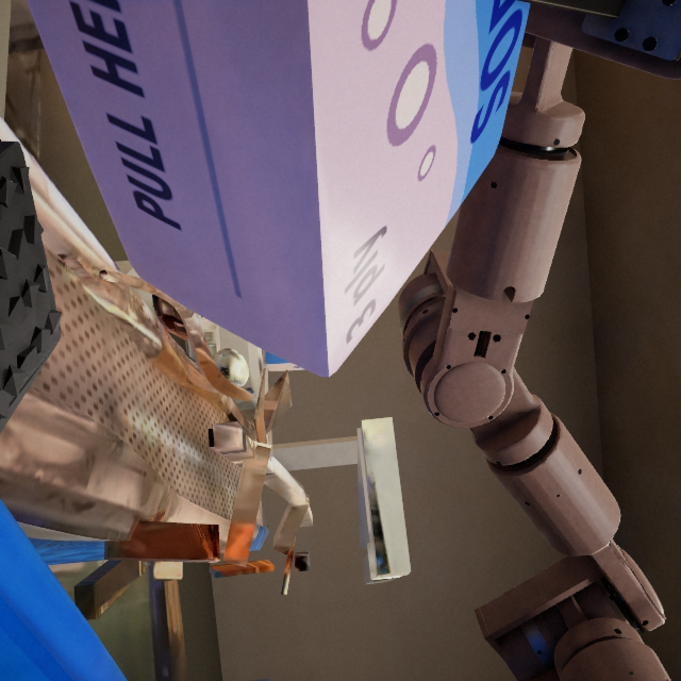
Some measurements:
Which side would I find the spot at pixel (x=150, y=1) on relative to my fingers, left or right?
left
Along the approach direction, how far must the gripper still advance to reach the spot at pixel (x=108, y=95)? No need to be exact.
2 inches
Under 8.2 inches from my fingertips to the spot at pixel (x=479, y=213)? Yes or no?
no
